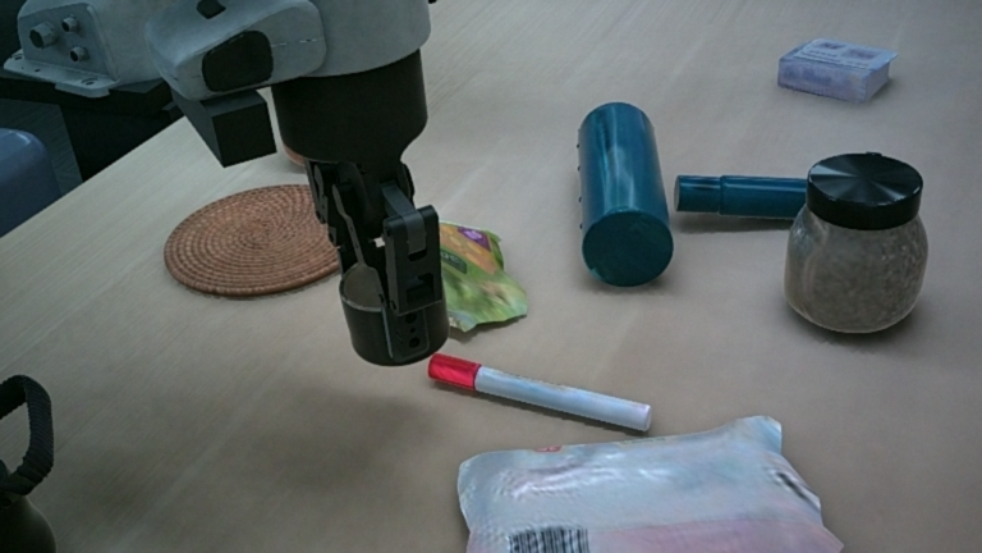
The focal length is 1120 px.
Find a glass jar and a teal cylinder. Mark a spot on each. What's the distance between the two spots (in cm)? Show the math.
Glass jar: at (833, 287), depth ≈ 69.3 cm
Teal cylinder: at (627, 172), depth ≈ 79.3 cm
Difference across the image ≈ 14.0 cm
Depth difference = 79.3 − 69.3 = 10.0 cm
Straight-line distance = √(difference across the image² + depth difference²) = √(14.0² + 10.0²) = 17.2 cm
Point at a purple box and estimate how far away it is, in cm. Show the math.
Location: (849, 67)
Edge pixels: (778, 60), (887, 79)
Size in the image = √((887 − 778)² + (79 − 60)²) = 111 px
Physical size ≈ 9.8 cm
Depth = focal length × physical size / size in the image = 1120 × 9.8 / 111 = 98.9 cm
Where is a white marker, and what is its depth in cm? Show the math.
Location: (559, 400)
Edge pixels: (475, 377), (650, 419)
Size in the image = √((650 − 475)² + (419 − 377)²) = 180 px
Physical size ≈ 11.1 cm
Depth = focal length × physical size / size in the image = 1120 × 11.1 / 180 = 69.1 cm
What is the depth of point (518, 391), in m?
0.678
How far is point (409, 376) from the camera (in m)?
0.717
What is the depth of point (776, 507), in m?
0.568
